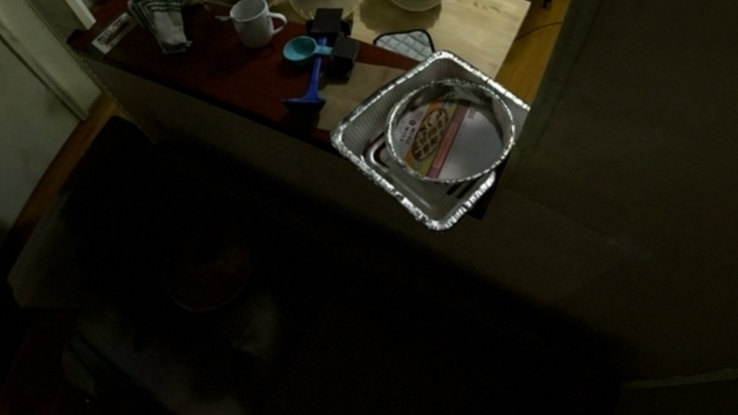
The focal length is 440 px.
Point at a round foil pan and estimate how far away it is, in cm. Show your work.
Location: (455, 114)
Opposite edges: (384, 131), (515, 131)
Size in pixels = 515 - 384 = 131 px
True size: about 23.0 cm
Depth = focal length * true size / size in pixels = 440 * 23.0 / 131 = 77.3 cm
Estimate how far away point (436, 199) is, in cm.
75.0
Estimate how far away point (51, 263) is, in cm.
123.7
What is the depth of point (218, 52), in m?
0.933
